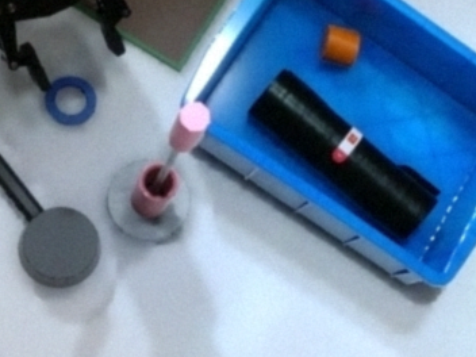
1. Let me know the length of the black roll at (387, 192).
Measured along its longest side, the black roll at (387, 192) is about 16.0 cm.
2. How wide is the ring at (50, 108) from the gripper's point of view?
From the image, the width of the ring at (50, 108) is estimated at 3.7 cm.
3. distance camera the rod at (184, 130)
Along the camera's viewing axis, the rod at (184, 130) is 53.3 cm out.
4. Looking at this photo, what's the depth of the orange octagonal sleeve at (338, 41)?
The orange octagonal sleeve at (338, 41) lies at roughly 80.4 cm from the camera.
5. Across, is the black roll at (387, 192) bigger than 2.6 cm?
Yes
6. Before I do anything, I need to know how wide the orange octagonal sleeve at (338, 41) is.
The real-world width of the orange octagonal sleeve at (338, 41) is close to 3.3 cm.
